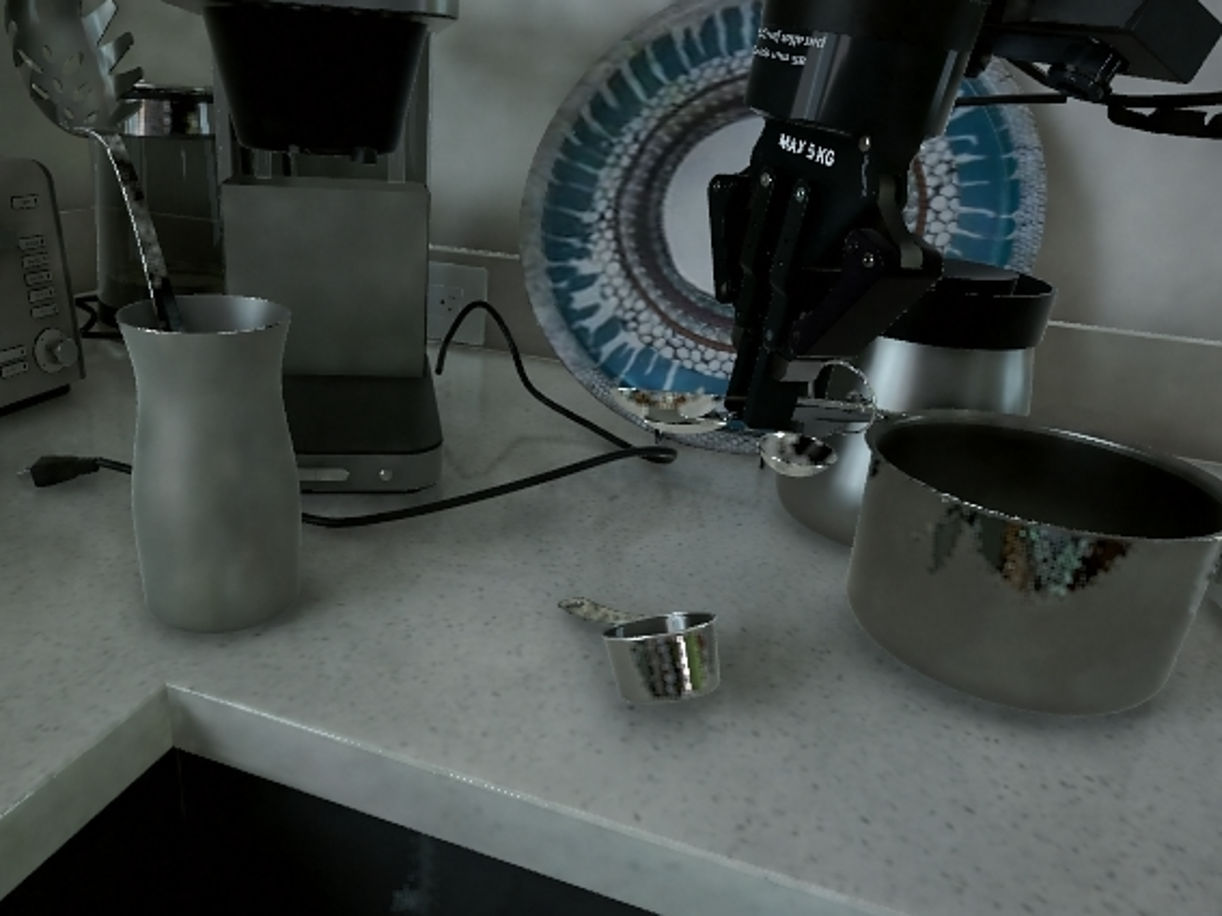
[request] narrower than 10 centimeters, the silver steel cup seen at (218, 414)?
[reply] Yep
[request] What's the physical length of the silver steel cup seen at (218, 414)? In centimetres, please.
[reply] 17.6
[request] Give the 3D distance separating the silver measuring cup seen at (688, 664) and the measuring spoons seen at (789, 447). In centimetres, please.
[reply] 10.6
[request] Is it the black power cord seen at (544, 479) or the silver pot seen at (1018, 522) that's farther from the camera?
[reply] black power cord
